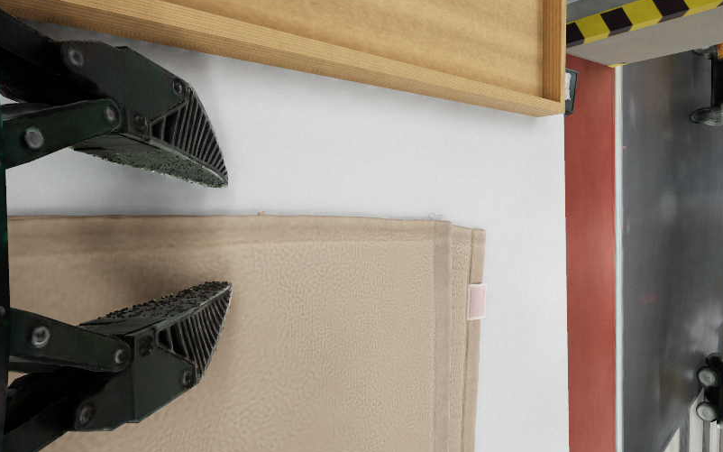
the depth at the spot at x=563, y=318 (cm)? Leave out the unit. 42.7
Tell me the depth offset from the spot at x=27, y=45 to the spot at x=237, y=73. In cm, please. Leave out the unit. 10.9
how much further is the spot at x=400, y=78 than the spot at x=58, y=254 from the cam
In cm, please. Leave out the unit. 7.5
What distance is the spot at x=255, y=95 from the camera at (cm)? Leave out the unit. 21.5
